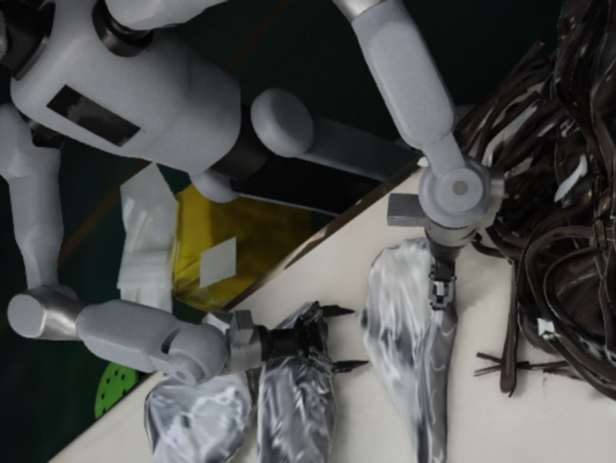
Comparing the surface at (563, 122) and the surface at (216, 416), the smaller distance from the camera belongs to the surface at (563, 122).
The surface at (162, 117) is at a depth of 1.21 m.
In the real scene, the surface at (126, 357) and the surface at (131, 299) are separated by 1.18 m, point to point.
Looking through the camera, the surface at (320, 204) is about 1.63 m away.
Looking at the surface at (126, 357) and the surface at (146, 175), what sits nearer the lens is the surface at (126, 357).
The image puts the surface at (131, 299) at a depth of 2.33 m.
